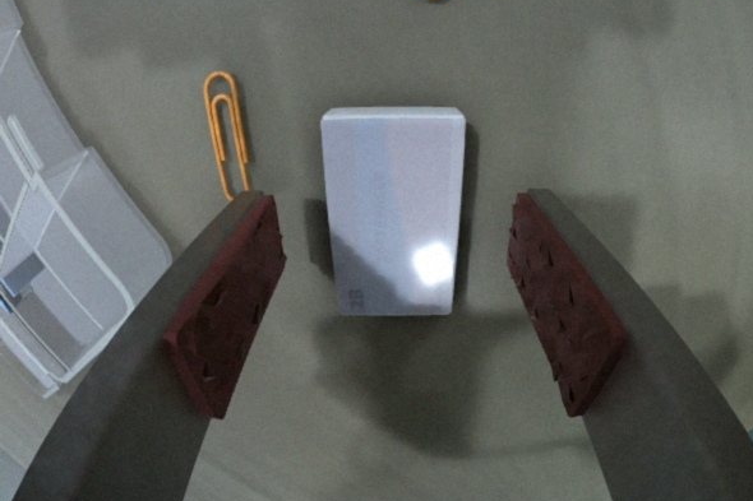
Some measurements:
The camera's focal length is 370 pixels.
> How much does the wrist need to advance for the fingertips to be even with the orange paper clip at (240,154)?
Around 14 millimetres.
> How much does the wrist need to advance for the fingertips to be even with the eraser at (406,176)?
Around 6 millimetres.
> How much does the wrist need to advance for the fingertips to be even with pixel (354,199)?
Around 6 millimetres.
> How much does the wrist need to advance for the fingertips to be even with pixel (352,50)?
Around 17 millimetres.
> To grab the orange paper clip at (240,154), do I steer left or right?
Left.
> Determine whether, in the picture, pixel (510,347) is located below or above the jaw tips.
Below.
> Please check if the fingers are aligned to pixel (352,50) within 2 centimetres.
No.
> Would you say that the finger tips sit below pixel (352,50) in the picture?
Yes.
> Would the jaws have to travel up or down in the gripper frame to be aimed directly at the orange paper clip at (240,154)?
Up.
